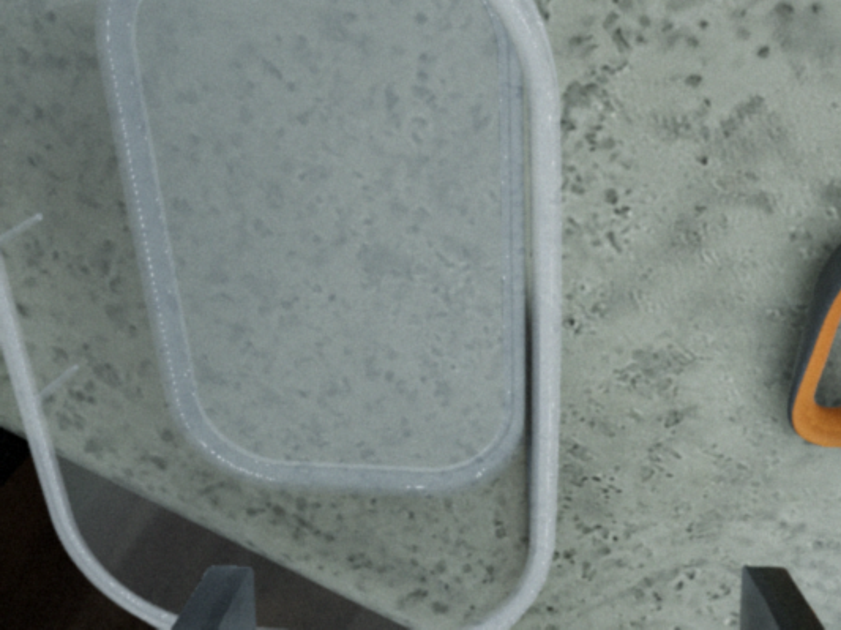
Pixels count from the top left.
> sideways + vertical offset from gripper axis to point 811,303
right: 81mm and up: 42mm
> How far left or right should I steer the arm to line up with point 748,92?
right: 61mm
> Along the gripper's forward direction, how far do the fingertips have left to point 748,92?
74mm
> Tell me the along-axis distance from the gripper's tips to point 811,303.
82mm
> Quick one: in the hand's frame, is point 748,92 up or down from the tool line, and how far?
up: 95mm
